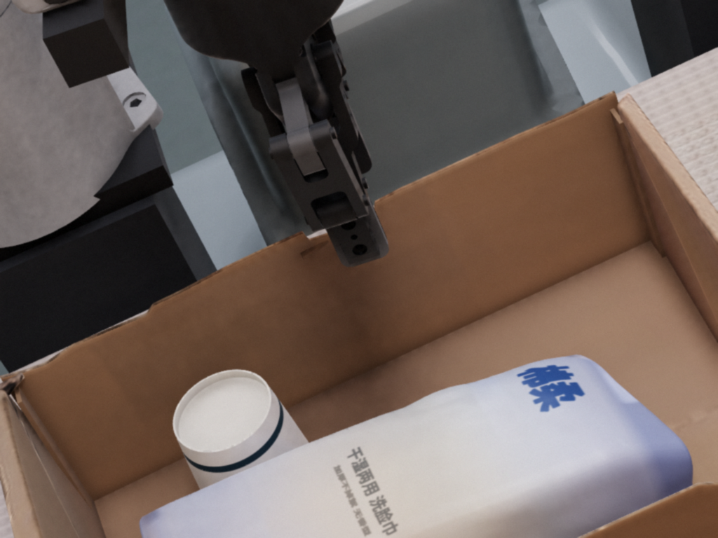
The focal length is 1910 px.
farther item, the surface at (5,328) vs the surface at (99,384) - The surface at (5,328).
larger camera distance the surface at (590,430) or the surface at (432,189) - The surface at (432,189).
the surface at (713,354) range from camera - 0.985 m.
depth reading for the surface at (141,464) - 1.044 m.
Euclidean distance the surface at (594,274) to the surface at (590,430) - 0.213 m.
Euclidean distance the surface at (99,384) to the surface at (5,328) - 0.268 m.
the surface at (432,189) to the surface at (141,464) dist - 0.224 m.
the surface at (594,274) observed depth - 1.049 m.
